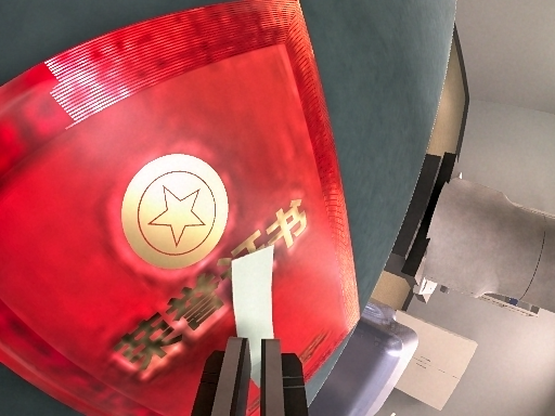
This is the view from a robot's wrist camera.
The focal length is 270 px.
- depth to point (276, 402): 6.3 centimetres
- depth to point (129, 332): 7.0 centimetres
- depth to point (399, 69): 16.6 centimetres
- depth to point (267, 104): 8.6 centimetres
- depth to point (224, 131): 7.8 centimetres
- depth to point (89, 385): 6.1 centimetres
